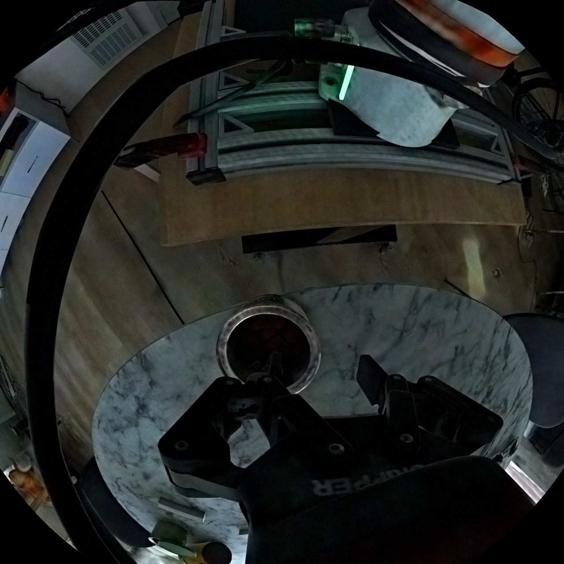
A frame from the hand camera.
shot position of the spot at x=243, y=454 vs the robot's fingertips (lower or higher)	lower
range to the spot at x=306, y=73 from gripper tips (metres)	0.366
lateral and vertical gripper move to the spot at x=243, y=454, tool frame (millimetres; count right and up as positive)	(-80, -187)
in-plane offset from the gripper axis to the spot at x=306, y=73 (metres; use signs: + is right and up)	(0.008, 0.349)
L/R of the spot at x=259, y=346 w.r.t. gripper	left
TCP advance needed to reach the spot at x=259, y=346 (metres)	0.072
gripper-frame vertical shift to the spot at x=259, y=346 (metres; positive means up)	-0.014
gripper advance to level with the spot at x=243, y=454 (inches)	3.1
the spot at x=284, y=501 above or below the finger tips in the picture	below
